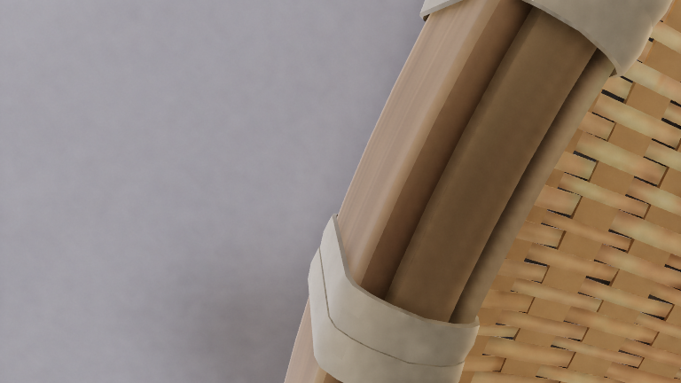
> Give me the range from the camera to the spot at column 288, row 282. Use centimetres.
12.7
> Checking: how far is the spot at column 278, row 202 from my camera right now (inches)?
4.8
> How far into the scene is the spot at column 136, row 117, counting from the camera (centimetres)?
11.2
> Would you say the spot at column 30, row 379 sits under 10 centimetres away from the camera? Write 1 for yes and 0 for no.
0
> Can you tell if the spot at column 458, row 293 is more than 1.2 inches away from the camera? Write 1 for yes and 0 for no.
1
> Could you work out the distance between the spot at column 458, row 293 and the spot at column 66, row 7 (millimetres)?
85
